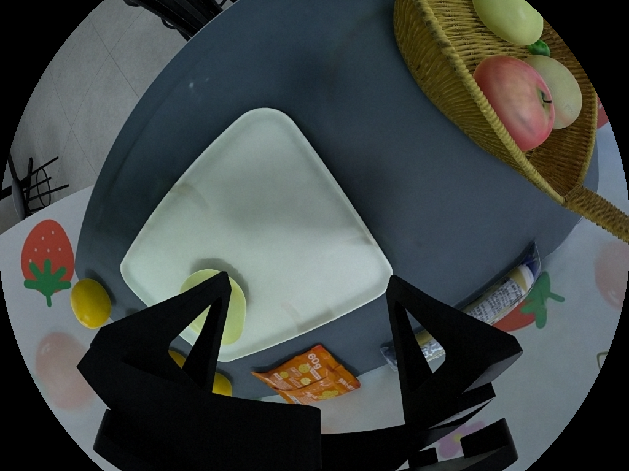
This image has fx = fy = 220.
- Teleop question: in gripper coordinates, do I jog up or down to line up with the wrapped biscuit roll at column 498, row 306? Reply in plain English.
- To aim directly at the wrapped biscuit roll at column 498, row 306, the end effector must shift, in its own frame, down.
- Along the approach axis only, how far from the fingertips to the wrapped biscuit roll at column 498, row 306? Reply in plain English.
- Only counting the approach direction, the wrapped biscuit roll at column 498, row 306 is forward of the fingertip plane by 2 in.
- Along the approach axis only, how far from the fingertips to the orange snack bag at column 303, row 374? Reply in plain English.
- Only counting the approach direction, the orange snack bag at column 303, row 374 is forward of the fingertip plane by 2 in.
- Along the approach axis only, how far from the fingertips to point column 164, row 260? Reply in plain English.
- Only counting the approach direction, point column 164, row 260 is forward of the fingertip plane by 4 in.
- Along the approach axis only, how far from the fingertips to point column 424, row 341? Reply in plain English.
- Only counting the approach direction, point column 424, row 341 is forward of the fingertip plane by 2 in.
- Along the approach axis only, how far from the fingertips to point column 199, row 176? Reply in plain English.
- Only counting the approach direction, point column 199, row 176 is forward of the fingertip plane by 4 in.
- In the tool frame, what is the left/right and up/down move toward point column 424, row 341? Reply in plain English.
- The sideways and vertical offset from the gripper's axis to point column 424, row 341 is 6 in to the right and 7 in down.
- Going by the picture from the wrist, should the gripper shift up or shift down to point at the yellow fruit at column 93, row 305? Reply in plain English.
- Per the wrist feed, pointing the jaws at the yellow fruit at column 93, row 305 needs a move down.
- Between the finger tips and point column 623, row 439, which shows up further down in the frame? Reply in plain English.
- Point column 623, row 439 is further down in the frame.
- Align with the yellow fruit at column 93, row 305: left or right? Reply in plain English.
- To center on the yellow fruit at column 93, row 305, the arm must translate left.
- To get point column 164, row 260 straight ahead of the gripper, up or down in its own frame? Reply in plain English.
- In the gripper frame, the vertical direction toward point column 164, row 260 is down.
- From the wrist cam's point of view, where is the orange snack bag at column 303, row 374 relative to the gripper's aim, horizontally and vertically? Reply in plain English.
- The planar move that aligns the end effector with the orange snack bag at column 303, row 374 is 1 in to the left and 10 in down.
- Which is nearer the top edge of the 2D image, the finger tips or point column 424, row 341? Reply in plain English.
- The finger tips are nearer the top of the 2D image than point column 424, row 341.
